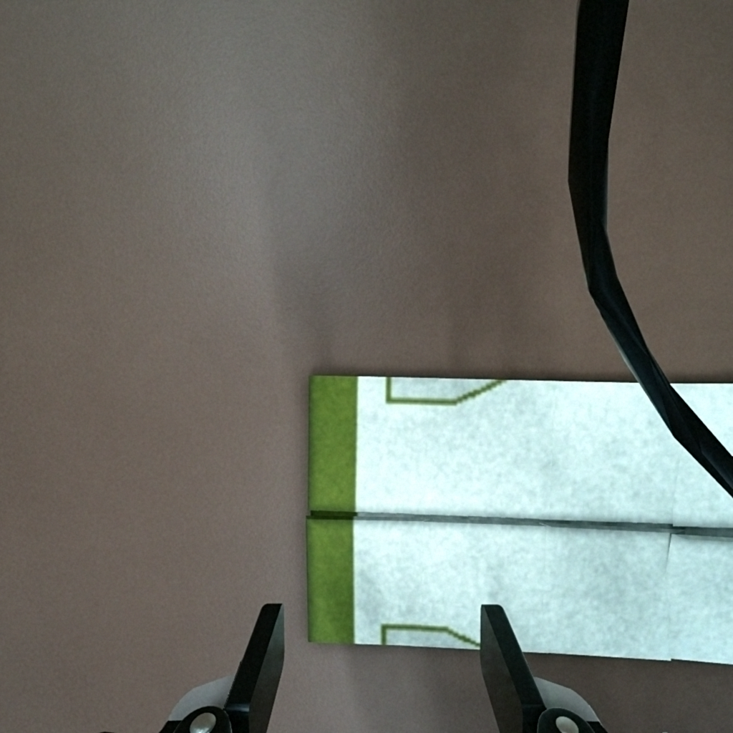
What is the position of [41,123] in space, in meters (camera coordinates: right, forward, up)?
(-0.184, 0.217, 0.137)

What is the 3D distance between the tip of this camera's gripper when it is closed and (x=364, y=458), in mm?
88

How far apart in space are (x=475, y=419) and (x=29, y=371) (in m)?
0.262

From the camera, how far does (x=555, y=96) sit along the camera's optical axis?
0.667ft

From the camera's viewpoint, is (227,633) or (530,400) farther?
(227,633)

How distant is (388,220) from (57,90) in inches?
7.87

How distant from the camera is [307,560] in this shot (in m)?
0.220

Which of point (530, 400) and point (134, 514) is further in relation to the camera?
point (134, 514)

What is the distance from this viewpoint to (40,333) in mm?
226

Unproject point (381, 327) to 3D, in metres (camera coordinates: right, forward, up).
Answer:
(0.009, 0.216, 0.022)

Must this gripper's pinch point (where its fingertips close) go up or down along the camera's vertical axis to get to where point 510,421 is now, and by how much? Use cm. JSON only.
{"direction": "up", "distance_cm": 5.6}

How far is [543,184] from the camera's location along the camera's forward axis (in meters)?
0.207

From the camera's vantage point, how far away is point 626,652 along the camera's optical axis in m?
0.215

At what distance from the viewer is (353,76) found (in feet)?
0.682

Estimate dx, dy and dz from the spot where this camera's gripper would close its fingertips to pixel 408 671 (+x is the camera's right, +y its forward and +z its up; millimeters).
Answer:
(21, 98, -97)

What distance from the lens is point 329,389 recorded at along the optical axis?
212 mm

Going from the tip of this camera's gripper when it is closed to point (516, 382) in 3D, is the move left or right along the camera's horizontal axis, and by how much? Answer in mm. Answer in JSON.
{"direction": "right", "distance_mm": 78}

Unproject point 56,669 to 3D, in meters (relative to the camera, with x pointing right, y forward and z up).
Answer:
(-0.195, 0.242, -0.191)

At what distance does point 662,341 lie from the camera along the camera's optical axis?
0.212 m

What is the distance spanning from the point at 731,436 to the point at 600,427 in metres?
0.066

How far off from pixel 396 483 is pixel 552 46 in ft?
0.809

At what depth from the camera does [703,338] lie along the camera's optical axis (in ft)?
0.692

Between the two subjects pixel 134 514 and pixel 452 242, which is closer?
pixel 452 242

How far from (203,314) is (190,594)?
0.557 ft

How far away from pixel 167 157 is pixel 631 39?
25.6 cm
